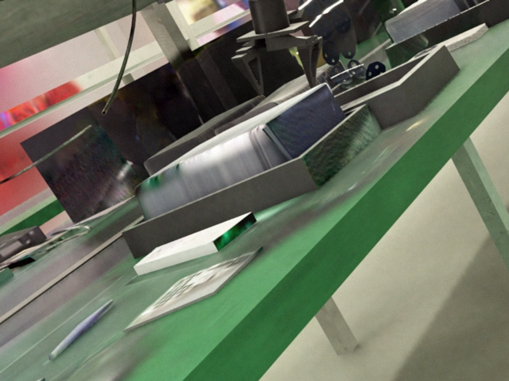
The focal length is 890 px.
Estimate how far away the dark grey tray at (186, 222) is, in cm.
133.2
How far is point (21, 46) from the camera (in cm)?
182.6
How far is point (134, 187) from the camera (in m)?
2.244
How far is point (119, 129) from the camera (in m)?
2.218
